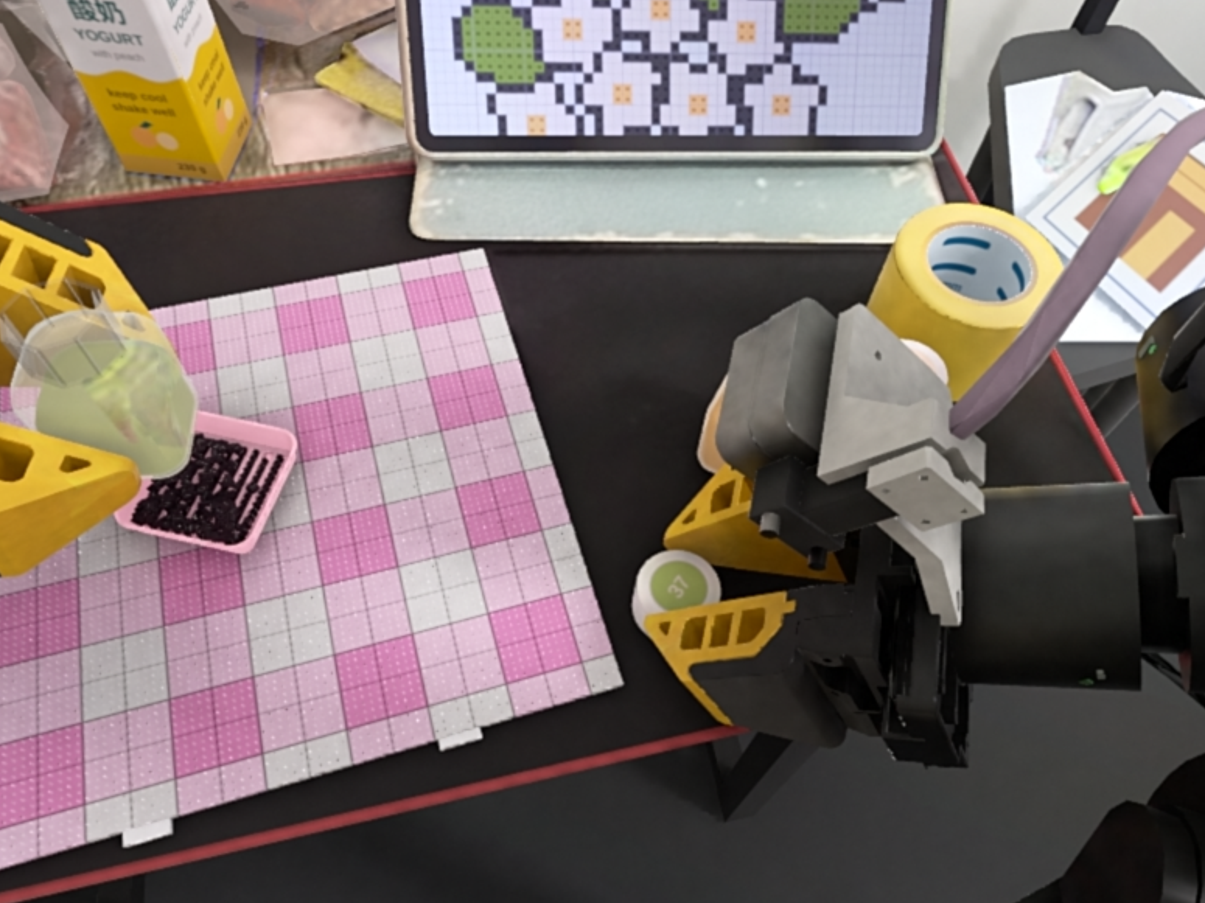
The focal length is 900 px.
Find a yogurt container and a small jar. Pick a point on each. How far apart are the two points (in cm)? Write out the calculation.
Yogurt container: at (128, 53), depth ≈ 37.0 cm
Small jar: at (62, 338), depth ≈ 22.5 cm
Offset across the image ≈ 15.7 cm
Depth offset = 37.0 - 22.5 = 14.5 cm
Distance = √(offset across the image² + depth offset²) = √(15.7² + 14.5²) = 21.4 cm
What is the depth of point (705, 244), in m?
0.421
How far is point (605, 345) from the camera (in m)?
0.387
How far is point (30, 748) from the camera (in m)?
0.288
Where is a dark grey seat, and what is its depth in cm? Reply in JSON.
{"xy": [1096, 59], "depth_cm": 77.5}
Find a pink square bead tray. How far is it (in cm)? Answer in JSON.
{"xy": [280, 439], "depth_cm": 34.0}
